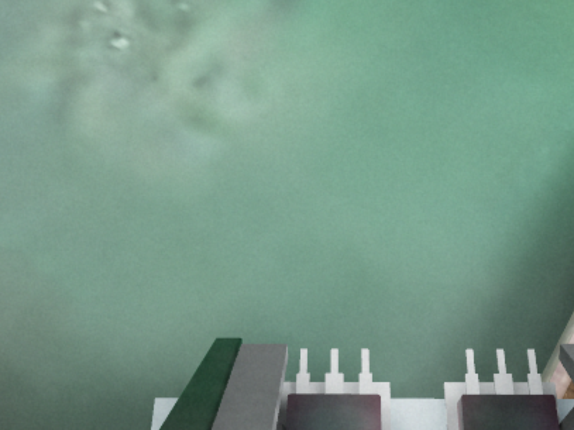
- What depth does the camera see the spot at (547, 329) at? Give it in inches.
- Roughly 7.8 inches.
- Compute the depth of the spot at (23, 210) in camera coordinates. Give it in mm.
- It's 232 millimetres away.
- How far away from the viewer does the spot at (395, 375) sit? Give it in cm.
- Its depth is about 19.5 centimetres.
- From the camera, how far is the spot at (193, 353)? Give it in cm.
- That's 20.4 centimetres.
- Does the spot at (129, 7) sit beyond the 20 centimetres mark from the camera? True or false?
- true
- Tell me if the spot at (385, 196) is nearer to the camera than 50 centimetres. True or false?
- true
